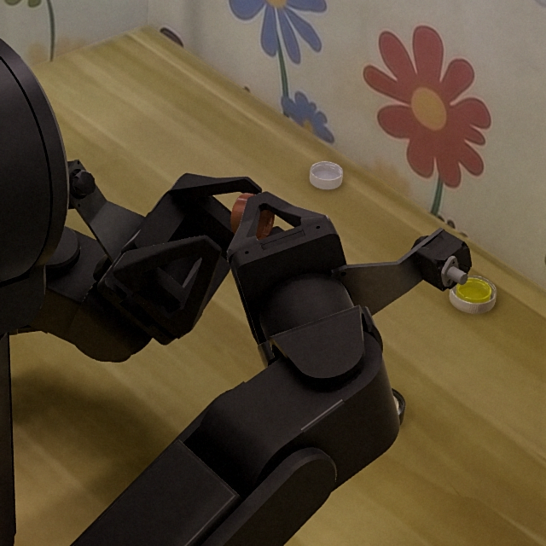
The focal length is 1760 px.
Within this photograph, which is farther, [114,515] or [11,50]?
[114,515]

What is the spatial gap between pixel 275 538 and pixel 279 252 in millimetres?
174

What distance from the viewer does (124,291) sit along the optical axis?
1.210 m

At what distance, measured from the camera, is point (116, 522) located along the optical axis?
0.975m

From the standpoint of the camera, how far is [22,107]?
778 mm

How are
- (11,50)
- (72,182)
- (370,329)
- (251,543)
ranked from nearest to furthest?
(11,50)
(251,543)
(370,329)
(72,182)

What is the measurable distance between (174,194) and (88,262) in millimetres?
104

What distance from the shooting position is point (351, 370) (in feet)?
3.209

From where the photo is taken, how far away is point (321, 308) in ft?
3.386

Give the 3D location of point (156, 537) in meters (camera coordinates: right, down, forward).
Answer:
(-0.063, 0.144, 0.957)

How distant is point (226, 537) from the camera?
94.7cm

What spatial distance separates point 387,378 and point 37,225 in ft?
0.930

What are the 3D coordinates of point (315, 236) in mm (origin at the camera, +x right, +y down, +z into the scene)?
(25, -22, 1044)

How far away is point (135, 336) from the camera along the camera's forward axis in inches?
49.71

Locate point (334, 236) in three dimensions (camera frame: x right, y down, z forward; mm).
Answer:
(37, -22, 1045)

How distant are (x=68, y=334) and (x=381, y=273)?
32.6 cm

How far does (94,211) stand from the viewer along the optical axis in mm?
1227

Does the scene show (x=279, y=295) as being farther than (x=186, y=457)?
Yes

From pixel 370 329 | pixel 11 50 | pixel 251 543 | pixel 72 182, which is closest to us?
pixel 11 50

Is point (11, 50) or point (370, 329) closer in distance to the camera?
point (11, 50)

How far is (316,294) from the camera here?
1.042 m

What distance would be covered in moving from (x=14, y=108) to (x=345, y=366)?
0.934ft

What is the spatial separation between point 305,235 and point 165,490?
17.9 centimetres
